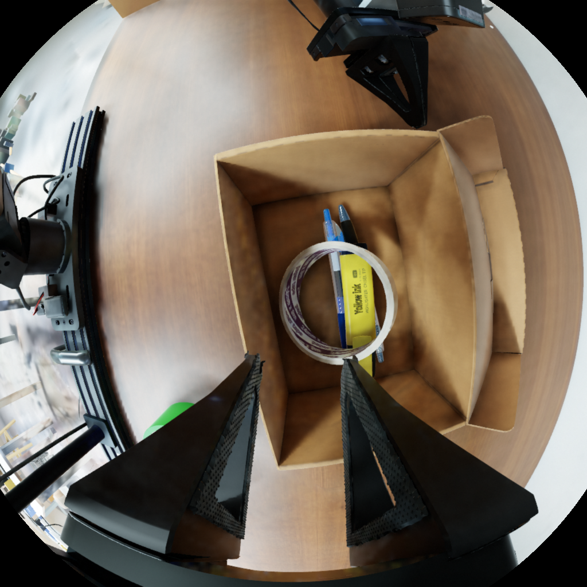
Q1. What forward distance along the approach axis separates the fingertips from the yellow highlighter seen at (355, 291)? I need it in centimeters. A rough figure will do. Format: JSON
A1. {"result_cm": 10}

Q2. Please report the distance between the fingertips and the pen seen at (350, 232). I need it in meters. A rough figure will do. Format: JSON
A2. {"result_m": 0.14}

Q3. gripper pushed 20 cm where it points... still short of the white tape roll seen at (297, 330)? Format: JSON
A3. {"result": false}

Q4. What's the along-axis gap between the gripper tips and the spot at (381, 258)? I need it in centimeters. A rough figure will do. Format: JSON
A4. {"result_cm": 13}

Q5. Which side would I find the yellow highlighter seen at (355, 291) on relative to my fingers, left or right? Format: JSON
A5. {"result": "right"}

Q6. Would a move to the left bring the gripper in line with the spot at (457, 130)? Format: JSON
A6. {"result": false}

